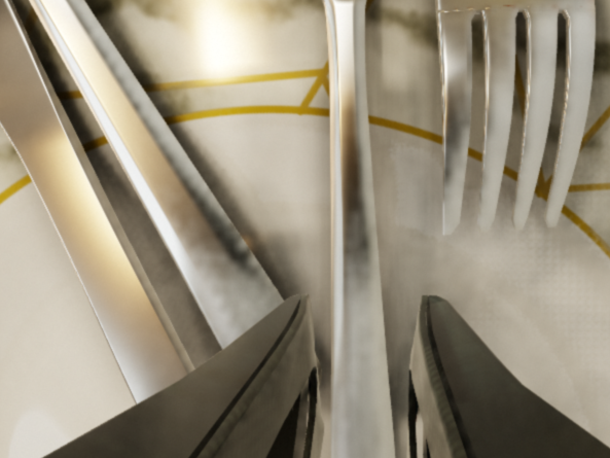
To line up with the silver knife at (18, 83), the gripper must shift left.
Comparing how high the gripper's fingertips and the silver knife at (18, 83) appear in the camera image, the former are lower.
